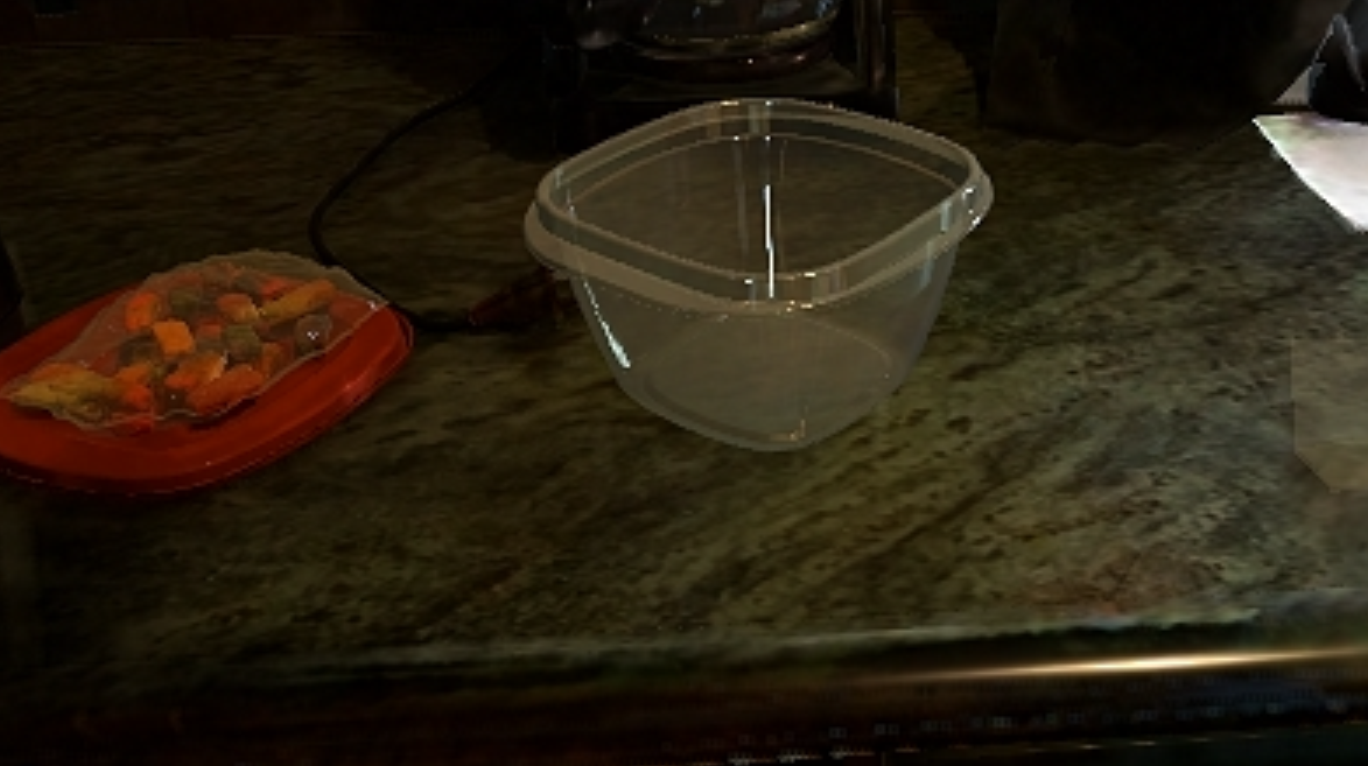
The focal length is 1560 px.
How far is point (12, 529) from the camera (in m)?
0.56
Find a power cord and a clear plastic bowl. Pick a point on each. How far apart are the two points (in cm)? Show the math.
Power cord: pixel (530, 288), depth ~ 67.2 cm
Clear plastic bowl: pixel (813, 313), depth ~ 54.5 cm
Gap in the image plane ~ 12.5 cm
Depth gap = 67.2 - 54.5 = 12.7 cm
Straight-line distance = sqrt(gap in the image plane**2 + depth gap**2) = sqrt(12.5**2 + 12.7**2) = 17.8 cm
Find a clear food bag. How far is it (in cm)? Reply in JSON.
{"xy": [239, 306], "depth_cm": 64.8}
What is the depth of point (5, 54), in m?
1.03
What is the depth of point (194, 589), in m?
0.52
